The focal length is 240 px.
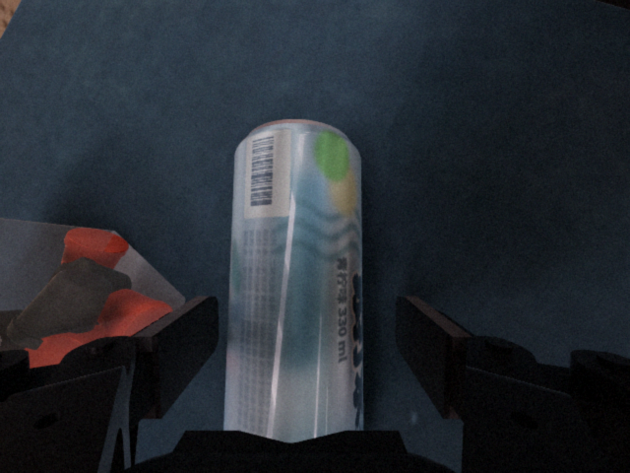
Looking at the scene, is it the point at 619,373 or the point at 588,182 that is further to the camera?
the point at 588,182

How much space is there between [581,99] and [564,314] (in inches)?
4.00

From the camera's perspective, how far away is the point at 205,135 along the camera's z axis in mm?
159

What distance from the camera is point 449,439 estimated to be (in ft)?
0.37

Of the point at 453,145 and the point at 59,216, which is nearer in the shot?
the point at 453,145

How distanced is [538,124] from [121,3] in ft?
0.97

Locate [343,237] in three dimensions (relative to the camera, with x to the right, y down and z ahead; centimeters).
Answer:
(1.0, 0.1, 8.7)

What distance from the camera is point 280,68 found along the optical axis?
15.2cm

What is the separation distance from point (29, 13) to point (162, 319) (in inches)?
12.97

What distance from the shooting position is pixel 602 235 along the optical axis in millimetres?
108

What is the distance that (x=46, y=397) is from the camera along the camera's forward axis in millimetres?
32

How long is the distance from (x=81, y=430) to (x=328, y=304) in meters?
0.06

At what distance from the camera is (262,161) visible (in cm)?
8.6

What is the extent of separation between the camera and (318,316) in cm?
8.0

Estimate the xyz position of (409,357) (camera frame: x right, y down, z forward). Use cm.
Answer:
(3.3, 4.2, 8.4)

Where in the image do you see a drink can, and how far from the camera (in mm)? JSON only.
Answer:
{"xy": [288, 269], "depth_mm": 80}

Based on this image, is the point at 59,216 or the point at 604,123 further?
the point at 59,216

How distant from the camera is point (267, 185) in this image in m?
0.08
